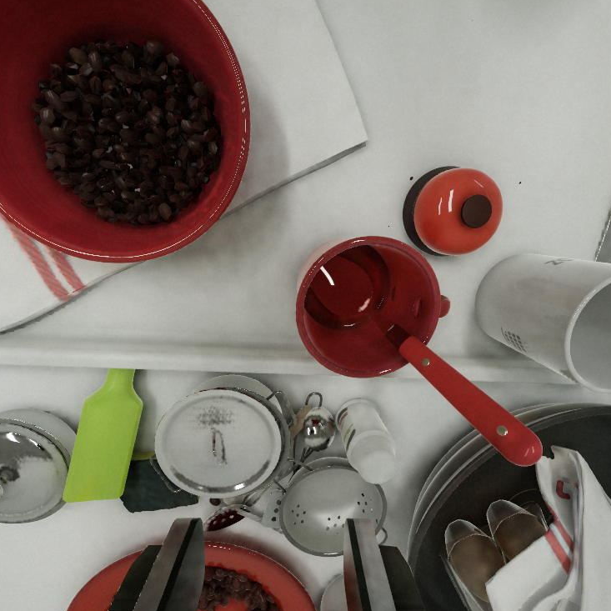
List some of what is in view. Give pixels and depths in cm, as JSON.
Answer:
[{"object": "small steel ladle", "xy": [323, 434], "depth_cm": 29.3}, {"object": "small steel bowl", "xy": [322, 486], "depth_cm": 32.8}, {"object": "dark beans", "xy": [112, 126], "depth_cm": 21.9}]

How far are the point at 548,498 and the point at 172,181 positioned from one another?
425 mm

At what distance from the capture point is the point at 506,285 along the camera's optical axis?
26.3cm

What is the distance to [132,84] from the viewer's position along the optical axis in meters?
0.220

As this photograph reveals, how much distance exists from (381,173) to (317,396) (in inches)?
7.88

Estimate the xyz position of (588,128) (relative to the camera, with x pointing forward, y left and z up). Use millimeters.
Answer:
(270, -227, 142)

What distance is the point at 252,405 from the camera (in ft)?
0.866

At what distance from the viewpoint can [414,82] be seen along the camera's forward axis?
0.819ft

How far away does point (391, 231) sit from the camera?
0.904ft

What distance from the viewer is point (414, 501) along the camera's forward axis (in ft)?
1.160

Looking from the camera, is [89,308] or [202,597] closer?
[89,308]

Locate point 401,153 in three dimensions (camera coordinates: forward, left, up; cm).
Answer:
(26.1, -7.5, 11.8)

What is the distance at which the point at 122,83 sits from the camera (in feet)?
0.711

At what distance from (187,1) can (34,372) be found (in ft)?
0.965

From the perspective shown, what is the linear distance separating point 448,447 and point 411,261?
0.228 m

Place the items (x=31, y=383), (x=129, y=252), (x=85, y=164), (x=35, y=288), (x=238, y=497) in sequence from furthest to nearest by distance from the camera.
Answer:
(x=238, y=497) → (x=31, y=383) → (x=35, y=288) → (x=85, y=164) → (x=129, y=252)

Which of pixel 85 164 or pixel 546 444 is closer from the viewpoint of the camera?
pixel 85 164

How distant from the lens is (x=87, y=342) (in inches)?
10.42
